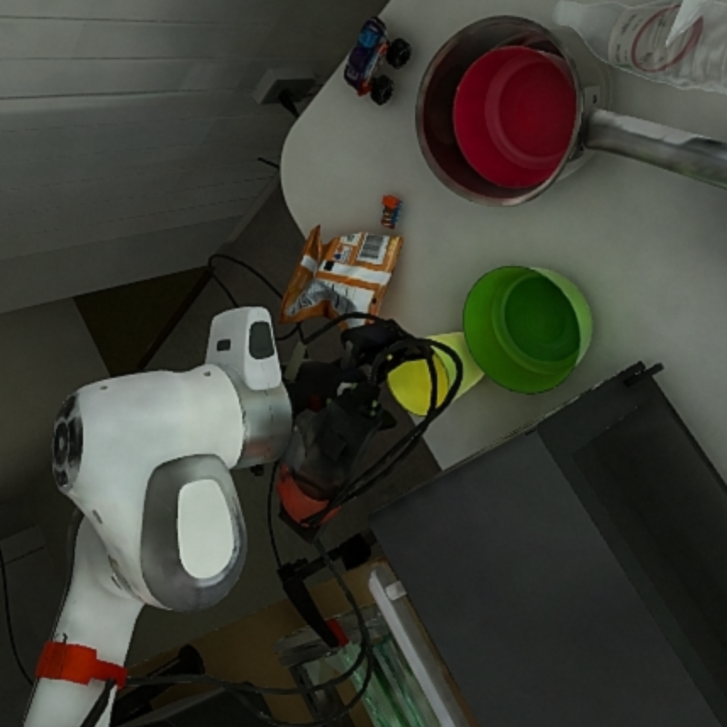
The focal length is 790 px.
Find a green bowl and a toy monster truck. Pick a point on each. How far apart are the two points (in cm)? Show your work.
Green bowl: pixel (512, 307), depth: about 76.9 cm
Toy monster truck: pixel (366, 82), depth: about 80.6 cm
Difference in the image plane: about 26.8 cm
Depth difference = 80.6 - 76.9 = 3.7 cm
Total distance = sqrt(difference in the image plane^2 + depth difference^2) = sqrt(26.8^2 + 3.7^2) = 27.1 cm
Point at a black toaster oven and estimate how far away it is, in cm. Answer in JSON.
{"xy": [621, 617], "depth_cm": 52.5}
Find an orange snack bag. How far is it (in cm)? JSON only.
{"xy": [366, 270], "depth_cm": 85.1}
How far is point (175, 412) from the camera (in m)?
0.58
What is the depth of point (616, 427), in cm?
59.4
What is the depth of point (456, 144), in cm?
73.2
